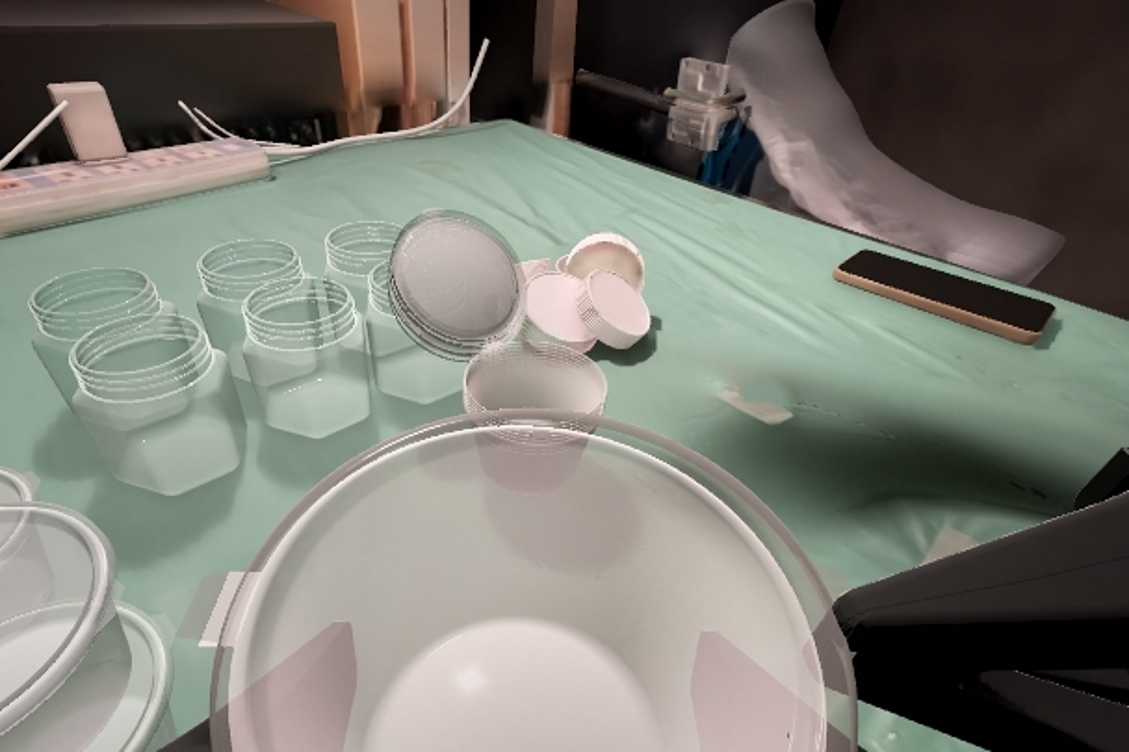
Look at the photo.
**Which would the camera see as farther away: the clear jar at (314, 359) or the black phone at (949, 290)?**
The black phone.

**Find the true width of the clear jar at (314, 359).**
5.9 centimetres.

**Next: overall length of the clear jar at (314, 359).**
8.7 centimetres.

